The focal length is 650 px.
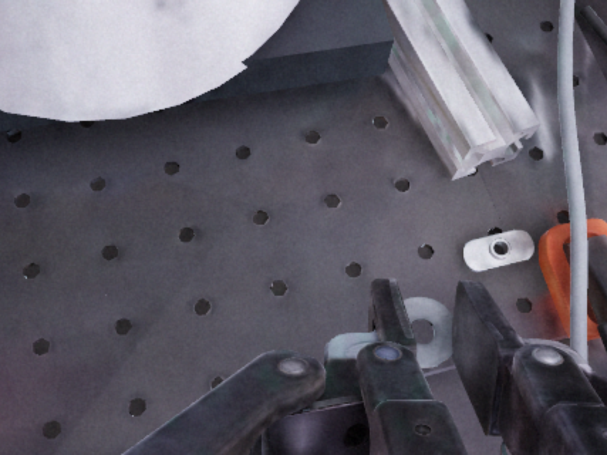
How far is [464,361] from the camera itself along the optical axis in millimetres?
160

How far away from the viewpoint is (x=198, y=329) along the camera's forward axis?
0.674ft

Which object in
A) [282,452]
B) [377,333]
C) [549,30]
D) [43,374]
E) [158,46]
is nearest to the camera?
[282,452]

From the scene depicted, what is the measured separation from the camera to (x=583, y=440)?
95 millimetres

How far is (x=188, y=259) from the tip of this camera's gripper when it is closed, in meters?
0.082

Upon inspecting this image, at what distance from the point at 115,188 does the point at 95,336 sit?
0.051 metres

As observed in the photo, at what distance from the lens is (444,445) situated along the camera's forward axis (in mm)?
93

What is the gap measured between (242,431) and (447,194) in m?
0.143

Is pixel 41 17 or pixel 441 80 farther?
pixel 441 80

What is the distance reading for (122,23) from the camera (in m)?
0.168

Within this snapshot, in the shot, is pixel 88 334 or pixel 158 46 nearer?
pixel 158 46

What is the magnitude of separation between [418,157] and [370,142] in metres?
0.018

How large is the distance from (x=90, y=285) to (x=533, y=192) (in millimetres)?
153

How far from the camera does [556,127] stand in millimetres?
238

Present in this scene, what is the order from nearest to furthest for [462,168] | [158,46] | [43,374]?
1. [158,46]
2. [43,374]
3. [462,168]

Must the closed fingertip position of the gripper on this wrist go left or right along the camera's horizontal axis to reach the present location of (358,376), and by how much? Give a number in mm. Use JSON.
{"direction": "left", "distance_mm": 21}

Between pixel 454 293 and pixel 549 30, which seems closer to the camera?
pixel 454 293

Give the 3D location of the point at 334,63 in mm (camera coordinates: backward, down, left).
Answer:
(-208, -52, -10)

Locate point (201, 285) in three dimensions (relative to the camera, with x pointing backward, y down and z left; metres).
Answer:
(-0.211, 0.019, 0.033)

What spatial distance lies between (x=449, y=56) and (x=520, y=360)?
134mm

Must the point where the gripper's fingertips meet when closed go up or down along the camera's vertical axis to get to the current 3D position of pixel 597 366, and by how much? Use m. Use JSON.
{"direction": "down", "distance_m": 0.024}

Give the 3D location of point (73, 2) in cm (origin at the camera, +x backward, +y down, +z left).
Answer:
(-15.9, -5.5, 5.6)

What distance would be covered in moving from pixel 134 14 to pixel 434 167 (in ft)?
0.374

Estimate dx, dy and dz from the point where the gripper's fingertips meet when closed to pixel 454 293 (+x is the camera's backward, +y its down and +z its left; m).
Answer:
(-0.041, -0.001, -0.018)

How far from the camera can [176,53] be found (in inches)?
7.15

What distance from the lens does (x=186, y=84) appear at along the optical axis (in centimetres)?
19.1

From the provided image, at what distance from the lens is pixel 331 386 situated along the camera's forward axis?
0.408ft
